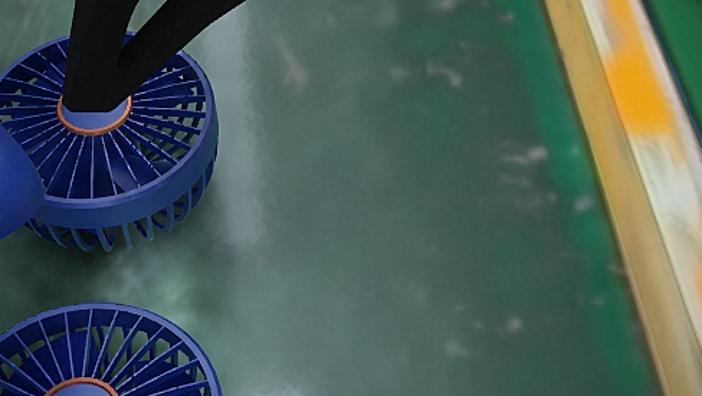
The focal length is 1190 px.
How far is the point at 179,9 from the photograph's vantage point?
283 mm

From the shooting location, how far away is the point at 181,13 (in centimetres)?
28.3

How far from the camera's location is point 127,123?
0.428 meters

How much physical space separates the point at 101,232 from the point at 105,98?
14.0 centimetres

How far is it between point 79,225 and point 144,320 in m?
0.050

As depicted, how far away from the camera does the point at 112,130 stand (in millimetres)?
424

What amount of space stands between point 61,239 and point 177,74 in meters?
0.074

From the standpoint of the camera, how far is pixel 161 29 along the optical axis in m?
0.284

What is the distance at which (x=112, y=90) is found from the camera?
287 mm

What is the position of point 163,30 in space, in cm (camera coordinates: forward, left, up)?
(28.4, 4.5, 4.0)

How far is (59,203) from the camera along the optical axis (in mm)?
408

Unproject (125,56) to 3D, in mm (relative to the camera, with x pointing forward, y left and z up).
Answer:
(285, 54, 34)

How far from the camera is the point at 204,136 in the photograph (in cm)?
42.6

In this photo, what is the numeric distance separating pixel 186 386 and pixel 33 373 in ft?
0.179

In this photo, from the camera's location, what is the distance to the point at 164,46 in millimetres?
286

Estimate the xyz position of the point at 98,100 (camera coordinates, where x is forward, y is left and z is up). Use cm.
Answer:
(28.6, 6.0, 2.3)
